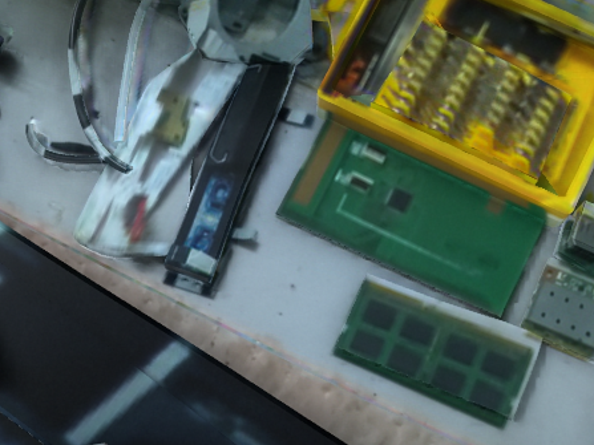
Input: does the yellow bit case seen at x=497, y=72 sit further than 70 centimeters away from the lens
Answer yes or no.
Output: no
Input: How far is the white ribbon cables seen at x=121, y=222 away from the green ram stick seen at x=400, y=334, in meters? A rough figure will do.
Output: Somewhere around 0.11 meters.
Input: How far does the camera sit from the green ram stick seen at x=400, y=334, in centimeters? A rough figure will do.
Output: Close to 34 centimeters.
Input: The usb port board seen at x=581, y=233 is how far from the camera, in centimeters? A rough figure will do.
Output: Estimated at 34 centimeters.
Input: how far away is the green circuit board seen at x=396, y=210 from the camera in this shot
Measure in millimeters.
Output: Close to 350 millimeters.
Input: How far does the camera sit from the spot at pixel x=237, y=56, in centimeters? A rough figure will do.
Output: Depth: 36 centimeters.
